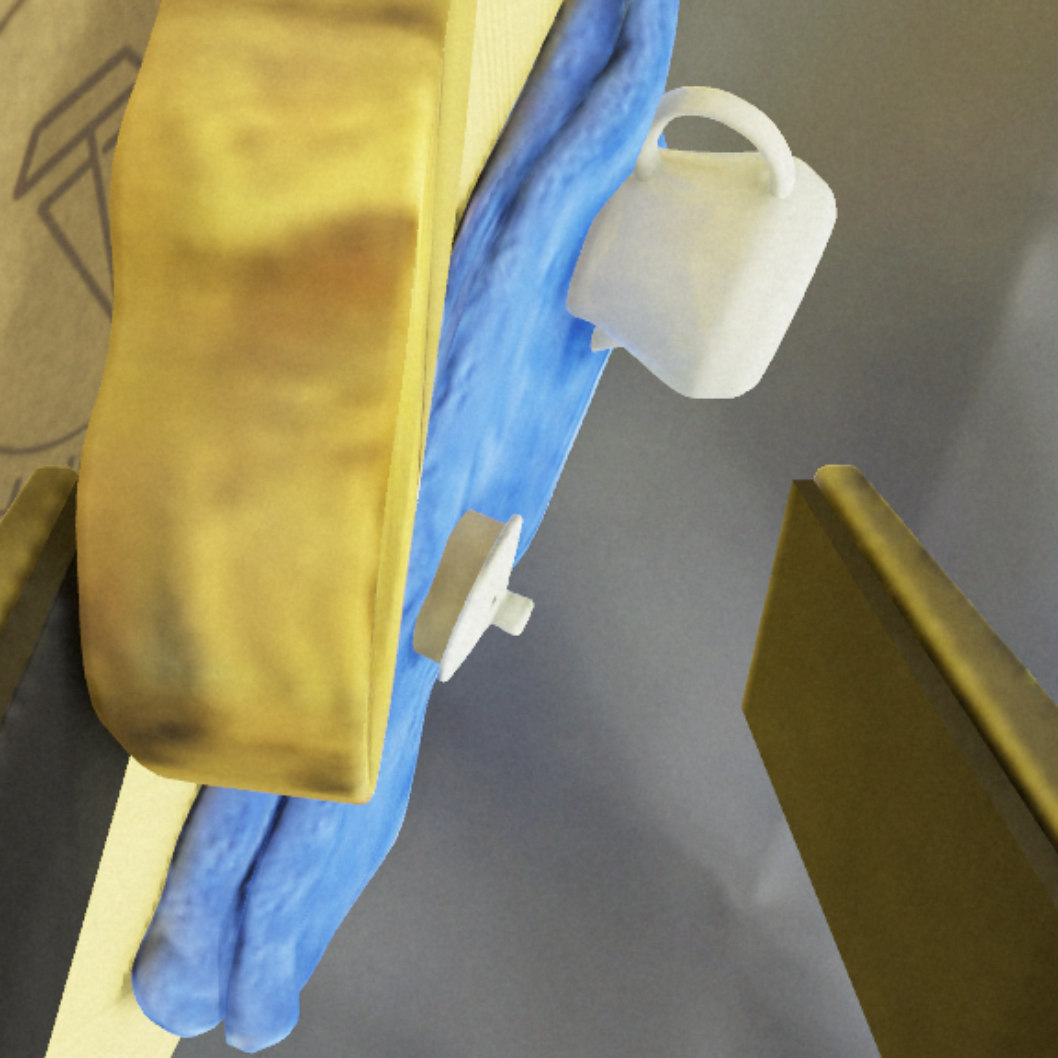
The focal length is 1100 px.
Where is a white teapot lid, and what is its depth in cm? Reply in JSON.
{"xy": [476, 594], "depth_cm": 34.5}
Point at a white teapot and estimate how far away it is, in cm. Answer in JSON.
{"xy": [717, 291], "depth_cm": 34.3}
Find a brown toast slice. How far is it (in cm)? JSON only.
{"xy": [281, 660], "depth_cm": 8.8}
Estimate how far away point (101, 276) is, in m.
0.14
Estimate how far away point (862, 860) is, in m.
0.09
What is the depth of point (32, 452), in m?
0.14
